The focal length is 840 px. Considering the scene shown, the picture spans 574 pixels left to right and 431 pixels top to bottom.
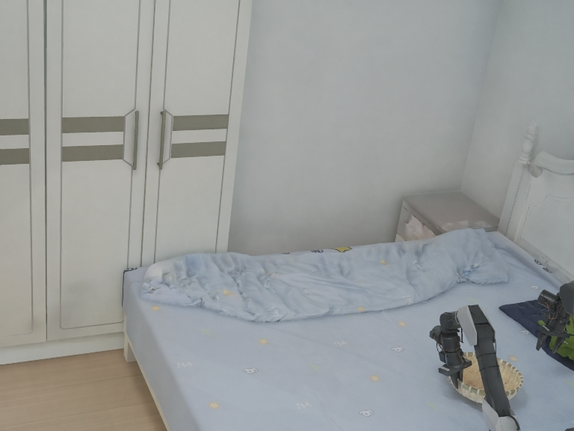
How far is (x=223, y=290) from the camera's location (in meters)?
3.422

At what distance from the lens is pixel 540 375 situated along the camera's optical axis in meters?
3.223

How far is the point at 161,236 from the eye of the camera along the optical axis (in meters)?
3.602

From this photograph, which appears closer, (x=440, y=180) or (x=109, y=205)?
(x=109, y=205)

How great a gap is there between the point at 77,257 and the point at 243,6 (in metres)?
1.233

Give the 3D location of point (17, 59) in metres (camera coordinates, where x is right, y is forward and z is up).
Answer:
(-0.978, 3.043, 0.566)

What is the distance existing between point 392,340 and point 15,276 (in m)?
1.551

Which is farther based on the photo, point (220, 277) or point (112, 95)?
point (220, 277)

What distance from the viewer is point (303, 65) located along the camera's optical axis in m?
4.085

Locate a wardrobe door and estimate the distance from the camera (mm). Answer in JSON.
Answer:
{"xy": [102, 98], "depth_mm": 3233}

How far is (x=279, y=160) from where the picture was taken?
14.004ft

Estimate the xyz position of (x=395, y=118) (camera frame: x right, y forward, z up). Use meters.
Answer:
(0.577, 4.445, 0.513)

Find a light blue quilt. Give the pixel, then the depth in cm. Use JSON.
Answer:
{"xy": [356, 289], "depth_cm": 361.0}

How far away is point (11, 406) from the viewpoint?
3.384 meters

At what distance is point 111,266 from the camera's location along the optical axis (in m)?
3.579

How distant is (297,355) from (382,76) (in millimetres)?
1750

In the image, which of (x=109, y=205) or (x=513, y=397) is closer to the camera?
(x=513, y=397)

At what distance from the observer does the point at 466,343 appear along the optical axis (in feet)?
11.025

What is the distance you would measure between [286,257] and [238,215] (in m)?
0.634
